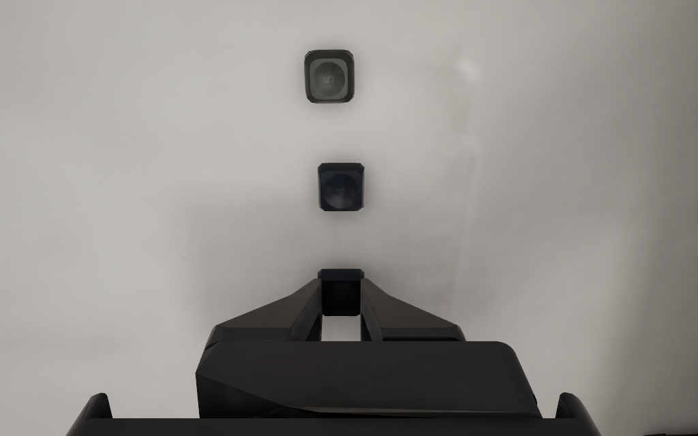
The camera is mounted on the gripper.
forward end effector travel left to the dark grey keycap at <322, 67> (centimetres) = 1.5
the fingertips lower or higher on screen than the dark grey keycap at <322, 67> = lower
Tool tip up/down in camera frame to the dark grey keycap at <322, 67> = up
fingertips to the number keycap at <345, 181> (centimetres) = 4.2
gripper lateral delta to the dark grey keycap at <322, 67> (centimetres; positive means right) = -0.6
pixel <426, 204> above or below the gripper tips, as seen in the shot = above
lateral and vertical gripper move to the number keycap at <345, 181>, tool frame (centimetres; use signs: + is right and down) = 0.2, -4.0
